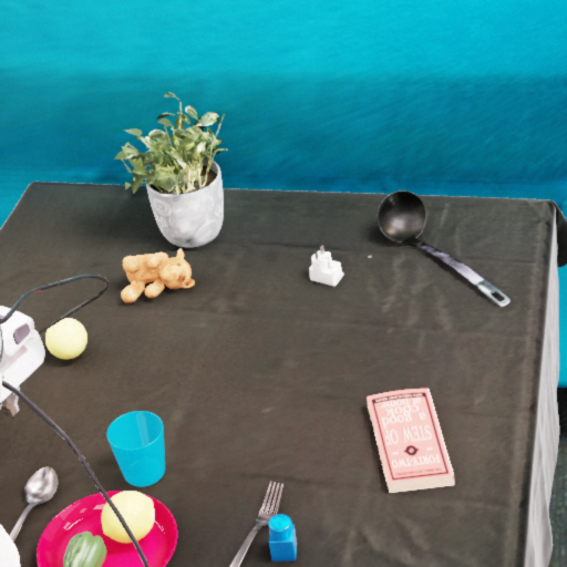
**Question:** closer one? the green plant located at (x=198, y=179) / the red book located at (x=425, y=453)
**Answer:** The red book is closest.

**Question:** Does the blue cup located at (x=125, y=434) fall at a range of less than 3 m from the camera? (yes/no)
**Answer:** yes

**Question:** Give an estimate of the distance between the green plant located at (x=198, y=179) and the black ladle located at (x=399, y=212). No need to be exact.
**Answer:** Somewhere around 0.3 m.

